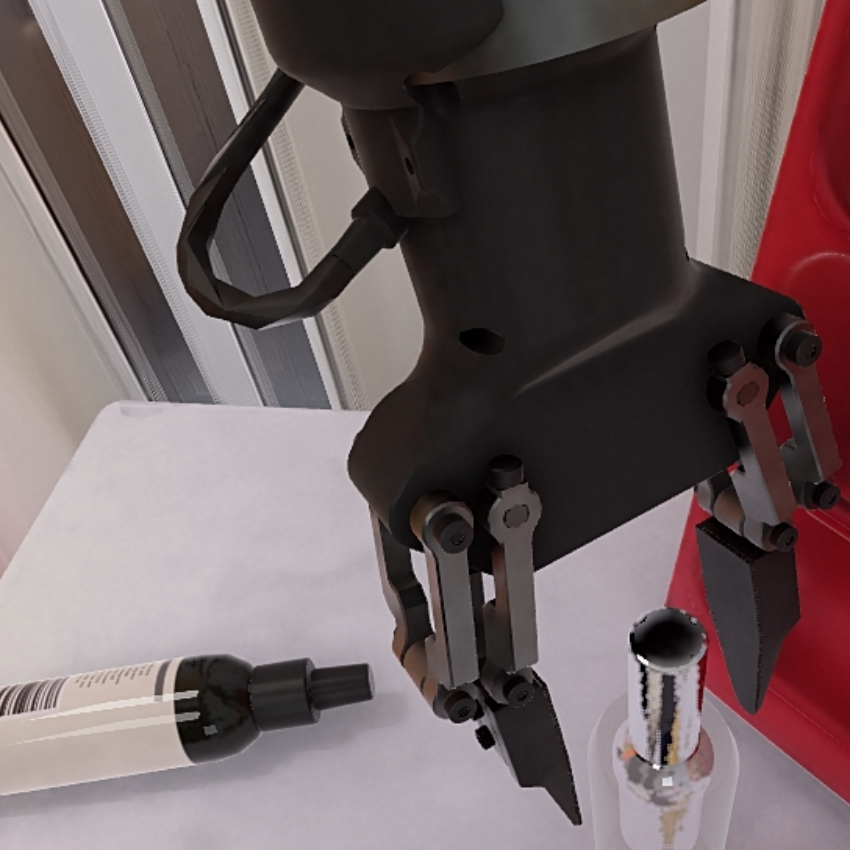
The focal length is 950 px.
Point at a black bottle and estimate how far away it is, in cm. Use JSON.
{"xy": [38, 746], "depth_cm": 33.9}
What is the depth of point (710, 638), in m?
0.33
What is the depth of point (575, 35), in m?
0.12
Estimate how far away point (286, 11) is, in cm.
12.8
